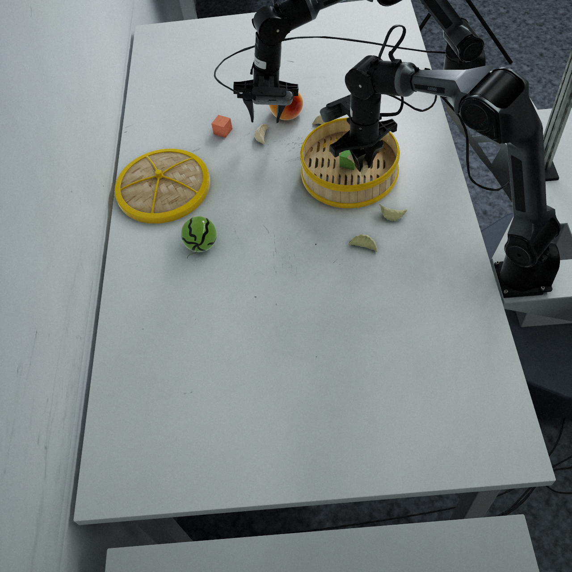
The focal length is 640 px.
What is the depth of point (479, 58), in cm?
151.9
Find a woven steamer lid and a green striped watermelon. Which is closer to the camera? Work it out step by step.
Woven steamer lid: pixel (140, 182), depth ≈ 144.6 cm
Green striped watermelon: pixel (203, 230), depth ≈ 130.6 cm
Depths: 130.6 < 144.6
Closer: green striped watermelon
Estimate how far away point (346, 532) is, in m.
1.016
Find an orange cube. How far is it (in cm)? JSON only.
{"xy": [222, 125], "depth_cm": 152.9}
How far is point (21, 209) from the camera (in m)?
1.012
